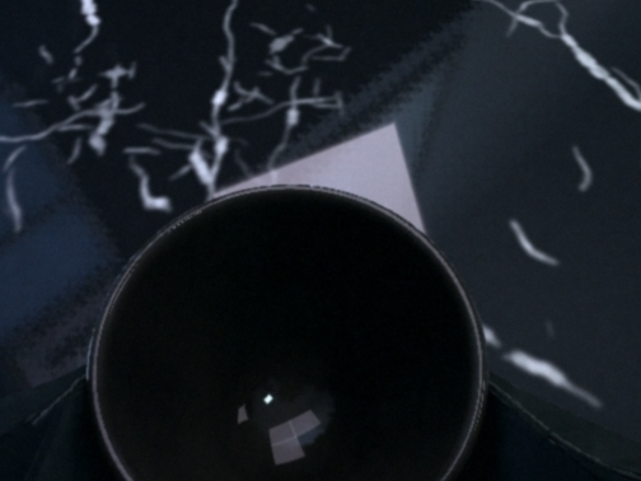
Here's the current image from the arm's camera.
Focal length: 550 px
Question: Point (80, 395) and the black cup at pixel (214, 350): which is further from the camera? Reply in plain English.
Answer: Comparing the black cup at pixel (214, 350) and point (80, 395), the more distant object is the black cup at pixel (214, 350).

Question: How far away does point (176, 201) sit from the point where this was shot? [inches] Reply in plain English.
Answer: Point (176, 201) lies at roughly 9.2 inches from the camera.

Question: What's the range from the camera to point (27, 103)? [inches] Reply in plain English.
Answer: Point (27, 103) has a depth from the camera of 10.3 inches.

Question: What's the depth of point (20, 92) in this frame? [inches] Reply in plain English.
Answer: The depth at point (20, 92) is 10.5 inches.

